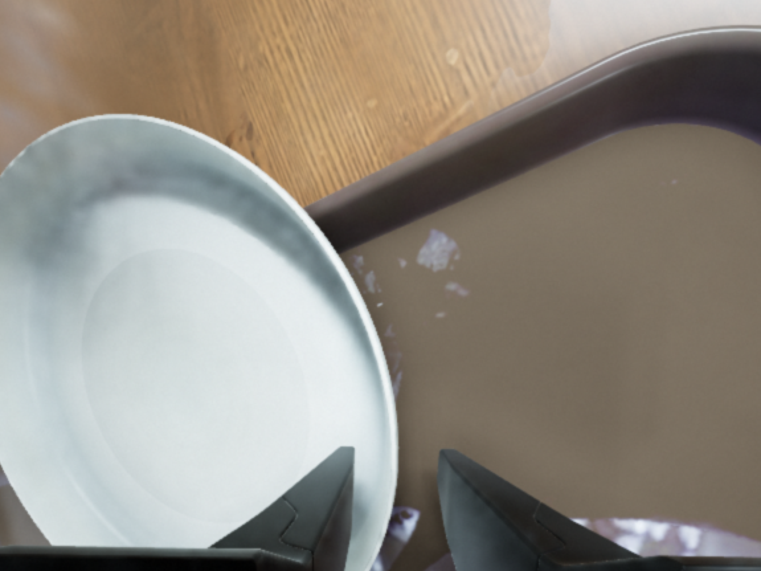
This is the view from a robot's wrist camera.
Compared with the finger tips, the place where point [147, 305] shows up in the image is higher.
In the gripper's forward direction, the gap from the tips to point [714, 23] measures 0.5 inches.
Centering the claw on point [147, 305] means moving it 3.6 inches to the left and 1.5 inches up.
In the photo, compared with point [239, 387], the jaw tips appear lower.
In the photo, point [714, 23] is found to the right of the gripper.
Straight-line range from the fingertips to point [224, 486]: 3.3 inches.
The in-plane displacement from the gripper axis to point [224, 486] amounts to 2.5 inches to the left and 1.3 inches down.
